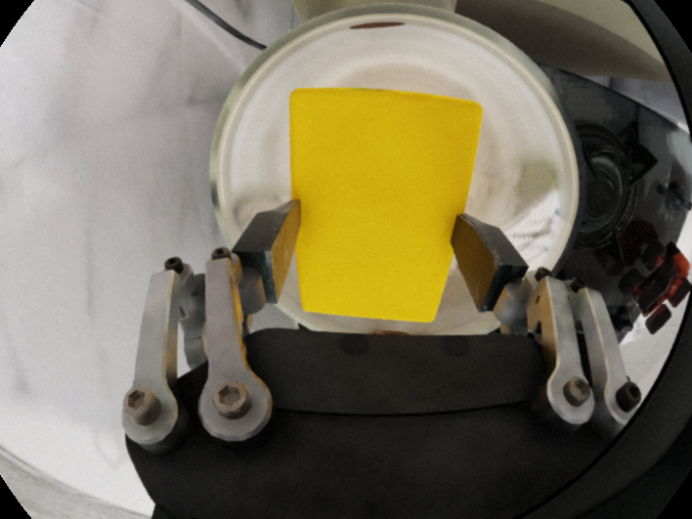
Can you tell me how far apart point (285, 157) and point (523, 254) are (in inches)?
7.24

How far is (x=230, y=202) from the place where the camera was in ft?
0.52

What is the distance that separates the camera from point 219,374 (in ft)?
0.11

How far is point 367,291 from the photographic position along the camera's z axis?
14.2cm

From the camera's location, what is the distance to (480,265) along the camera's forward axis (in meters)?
0.09

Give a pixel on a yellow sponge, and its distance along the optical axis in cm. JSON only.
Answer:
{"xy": [395, 258], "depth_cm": 12.9}

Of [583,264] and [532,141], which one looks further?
[583,264]

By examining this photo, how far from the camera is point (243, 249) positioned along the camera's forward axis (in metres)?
0.08

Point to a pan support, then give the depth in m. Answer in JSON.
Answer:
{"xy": [639, 163], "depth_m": 0.156}

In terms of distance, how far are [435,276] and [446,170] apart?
53 mm

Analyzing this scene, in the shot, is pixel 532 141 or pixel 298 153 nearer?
pixel 298 153

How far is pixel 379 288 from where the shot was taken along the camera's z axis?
14.1cm

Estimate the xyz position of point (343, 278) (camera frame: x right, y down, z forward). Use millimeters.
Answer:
(-1, 9, 139)

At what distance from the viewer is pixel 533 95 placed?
0.312 feet

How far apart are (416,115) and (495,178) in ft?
0.45

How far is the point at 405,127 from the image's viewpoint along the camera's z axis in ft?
0.32

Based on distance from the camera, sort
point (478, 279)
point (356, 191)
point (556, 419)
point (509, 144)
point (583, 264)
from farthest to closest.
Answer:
point (583, 264)
point (509, 144)
point (356, 191)
point (478, 279)
point (556, 419)

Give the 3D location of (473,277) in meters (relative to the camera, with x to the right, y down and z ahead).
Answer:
(0.047, 0.006, 0.095)

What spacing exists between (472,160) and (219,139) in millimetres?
123
